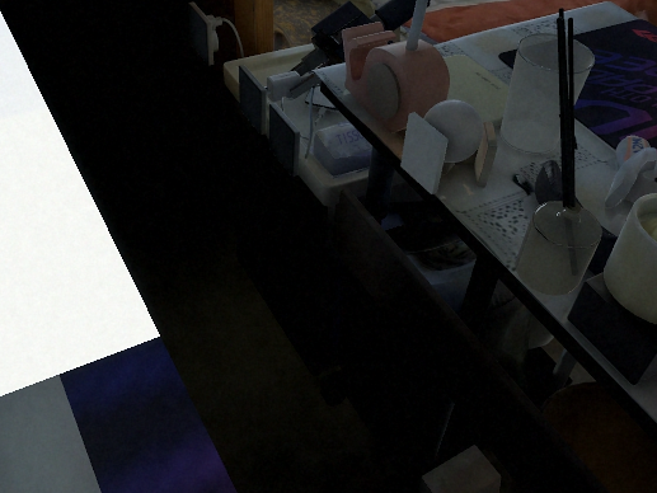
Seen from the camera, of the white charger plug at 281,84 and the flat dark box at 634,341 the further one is the white charger plug.
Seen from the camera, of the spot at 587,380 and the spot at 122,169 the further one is the spot at 122,169.
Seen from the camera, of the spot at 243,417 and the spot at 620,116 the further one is the spot at 243,417.
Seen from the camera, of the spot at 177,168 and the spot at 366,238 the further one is the spot at 177,168.
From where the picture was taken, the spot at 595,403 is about 45 inches away.
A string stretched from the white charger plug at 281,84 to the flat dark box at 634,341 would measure 30 inches.
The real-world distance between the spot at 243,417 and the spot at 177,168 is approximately 32 inches.
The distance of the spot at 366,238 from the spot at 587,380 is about 30 inches.
